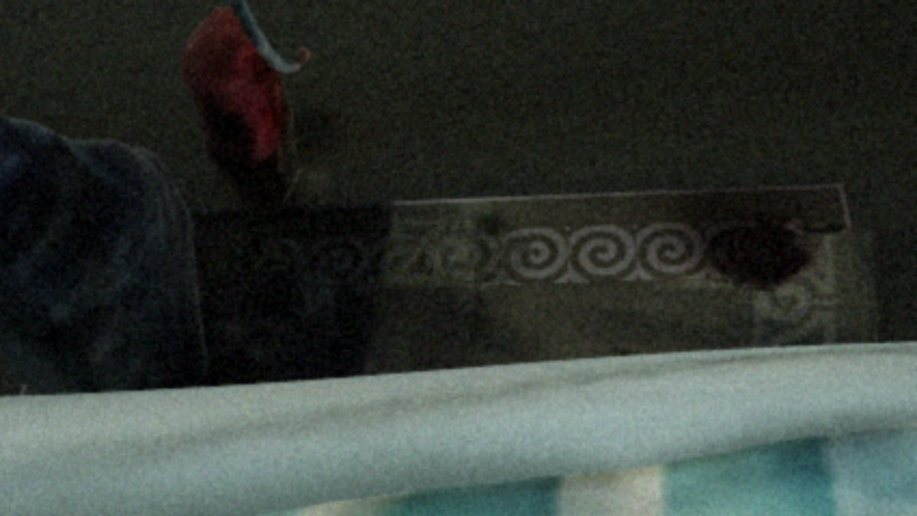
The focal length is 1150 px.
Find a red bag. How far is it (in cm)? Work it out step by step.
Pixel: (234, 44)
Opposite edges: (179, 65), (282, 74)
Size in the image = sqrt((282 - 179)**2 + (74 - 65)**2) = 103 px
Actual size ~ 13.9 cm
Distance = focal length * actual size / size in the image = 1150 * 13.9 / 103 = 155.2 cm
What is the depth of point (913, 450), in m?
0.27
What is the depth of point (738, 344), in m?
1.52
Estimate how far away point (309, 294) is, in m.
1.67
